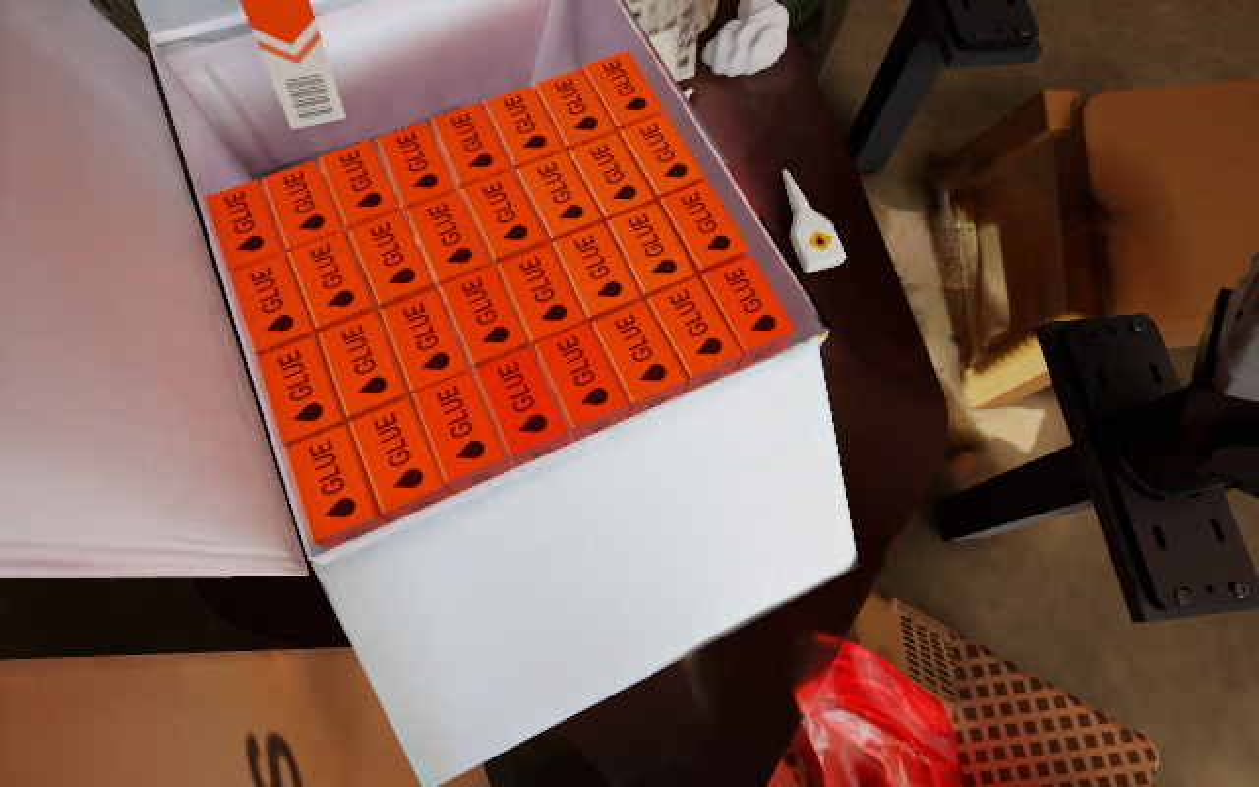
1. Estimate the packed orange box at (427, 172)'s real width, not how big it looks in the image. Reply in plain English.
Maybe 22 mm.
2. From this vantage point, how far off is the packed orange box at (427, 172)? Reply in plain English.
It's about 293 mm away.
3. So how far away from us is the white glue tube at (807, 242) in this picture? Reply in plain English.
The depth is 519 mm.
